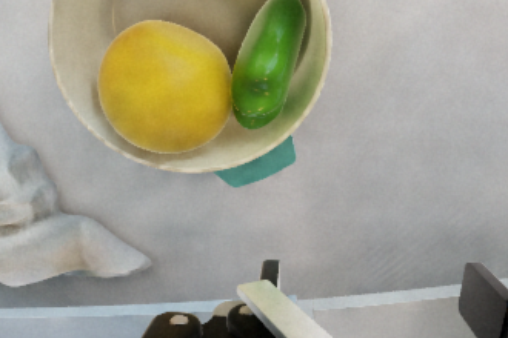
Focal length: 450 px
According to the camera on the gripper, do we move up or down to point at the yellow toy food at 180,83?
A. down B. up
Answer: B.
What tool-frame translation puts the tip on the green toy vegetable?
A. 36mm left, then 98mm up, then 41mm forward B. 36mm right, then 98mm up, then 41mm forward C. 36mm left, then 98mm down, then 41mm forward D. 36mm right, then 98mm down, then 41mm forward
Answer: A.
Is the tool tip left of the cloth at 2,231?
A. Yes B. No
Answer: B.
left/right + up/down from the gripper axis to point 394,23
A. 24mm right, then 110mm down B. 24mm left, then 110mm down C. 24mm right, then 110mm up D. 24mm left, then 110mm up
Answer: C.
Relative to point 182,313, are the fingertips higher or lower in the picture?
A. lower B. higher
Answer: B.
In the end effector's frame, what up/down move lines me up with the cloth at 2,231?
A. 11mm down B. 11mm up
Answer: A.
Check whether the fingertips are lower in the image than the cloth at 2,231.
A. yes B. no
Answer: A.
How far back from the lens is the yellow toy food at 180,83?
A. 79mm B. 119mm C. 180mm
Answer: C.
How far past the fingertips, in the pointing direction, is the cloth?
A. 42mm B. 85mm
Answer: B.
